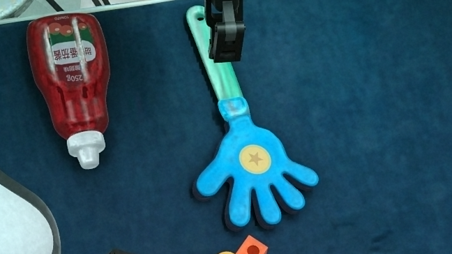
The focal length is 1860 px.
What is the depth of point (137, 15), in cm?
209.8
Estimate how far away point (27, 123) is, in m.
2.051
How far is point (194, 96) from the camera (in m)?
2.069
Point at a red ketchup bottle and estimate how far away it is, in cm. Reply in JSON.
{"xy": [81, 58], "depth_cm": 203.1}
